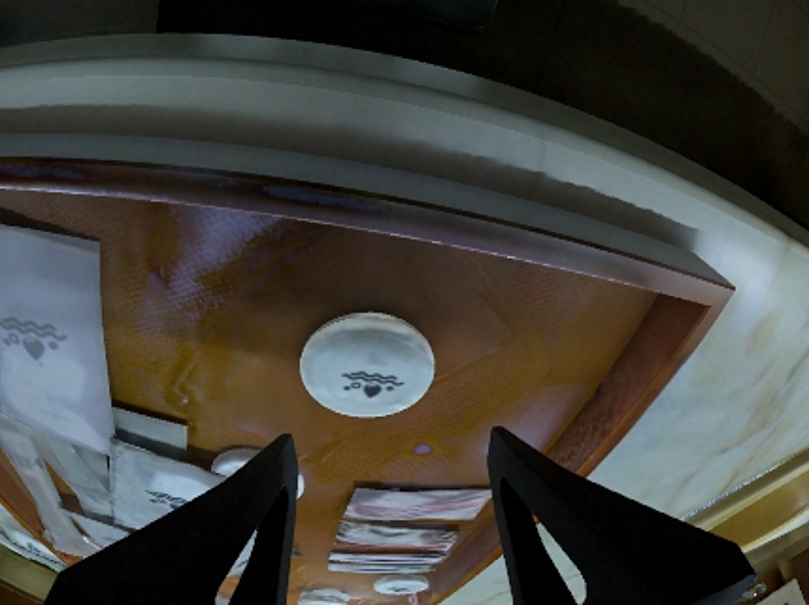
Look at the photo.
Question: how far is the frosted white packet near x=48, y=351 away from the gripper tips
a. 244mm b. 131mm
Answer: b

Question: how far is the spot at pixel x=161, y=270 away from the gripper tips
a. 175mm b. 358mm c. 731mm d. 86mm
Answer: d

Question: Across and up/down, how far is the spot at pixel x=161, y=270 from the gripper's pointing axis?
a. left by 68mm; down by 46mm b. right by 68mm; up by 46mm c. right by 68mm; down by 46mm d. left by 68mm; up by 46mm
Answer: d

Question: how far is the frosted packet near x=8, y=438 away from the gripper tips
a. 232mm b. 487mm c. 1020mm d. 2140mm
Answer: a

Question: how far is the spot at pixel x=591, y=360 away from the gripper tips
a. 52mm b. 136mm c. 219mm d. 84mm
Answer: d

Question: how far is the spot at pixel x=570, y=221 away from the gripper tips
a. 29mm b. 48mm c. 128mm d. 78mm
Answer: d

